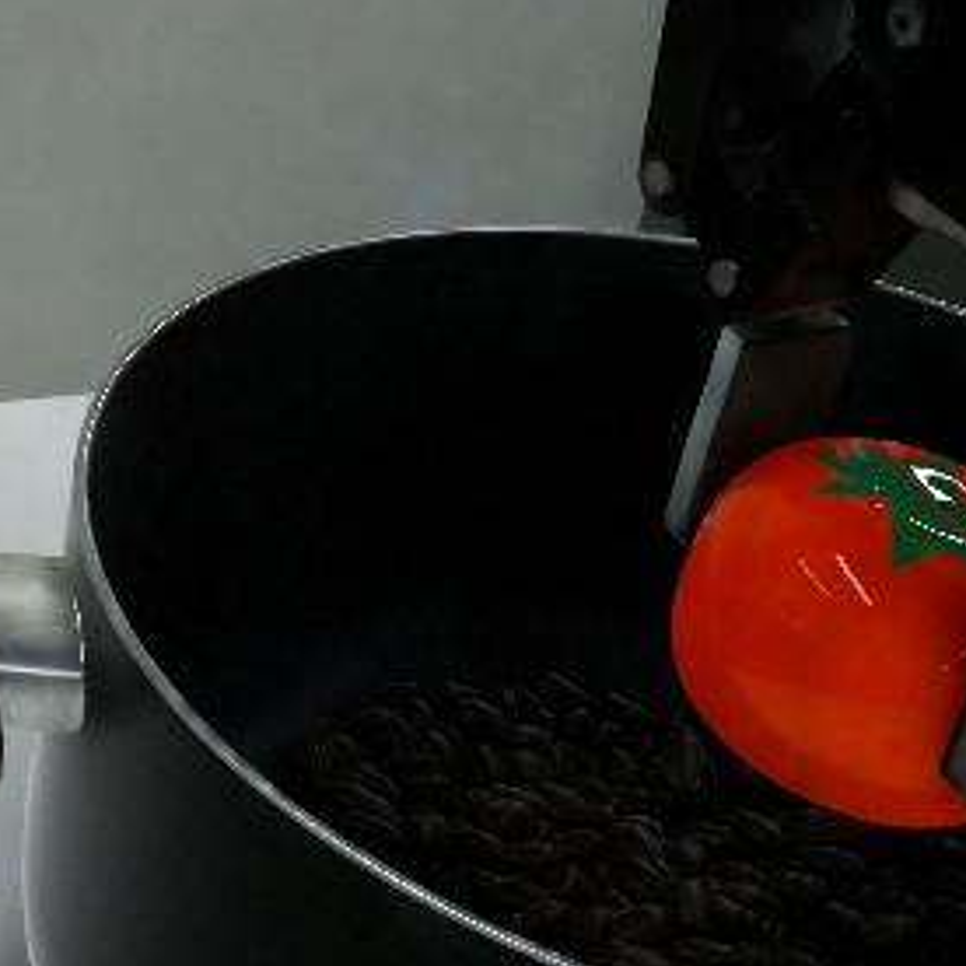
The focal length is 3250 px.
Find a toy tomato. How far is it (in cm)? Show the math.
Location: (789, 670)
Opposite edges: (830, 808), (868, 437)
Size in the image = √((868 − 830)² + (808 − 437)²) = 373 px
Real size ≈ 5.5 cm
Depth = focal length × real size / size in the image = 3250 × 5.5 / 373 = 47.9 cm
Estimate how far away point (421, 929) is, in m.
0.451
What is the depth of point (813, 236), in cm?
45.1
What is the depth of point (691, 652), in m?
0.463
